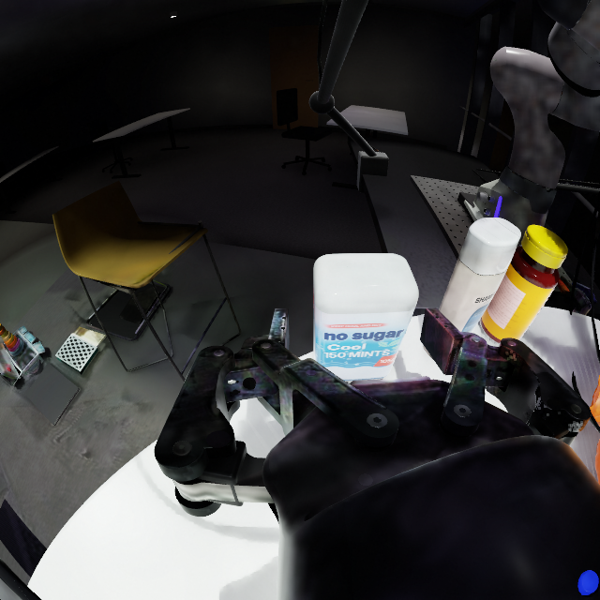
Q1. Tell me if the shampoo bottle @ 461,312 is beyond 0.4 m from the camera. (Y/N)
A1. N

Q2. Tell me if the surface at 532,188 is beyond 0.2 m from the camera. (Y/N)
A2. Y

Q3. Tell me if the surface at 107,347 is beyond 1 m from the camera. (Y/N)
A3. Y

Q4. Tell me if the mint container @ 382,309 is beyond 0.2 m from the camera. (Y/N)
A4. N

Q5. Tell me if the white perforated square @ 72,355 is beyond 3 m from the camera. (Y/N)
A5. N

Q6. Tell me if the yellow chair @ 105,253 is beyond 2 m from the camera. (Y/N)
A6. N

Q7. how far is the shampoo bottle @ 461,312 from the dark gray square slab @ 46,397 in real life
A7. around 1.99 m

Q8. Is the surface at 236,273 in front of the dark gray square slab @ 46,397, as seen from the camera? (Y/N)
A8. N

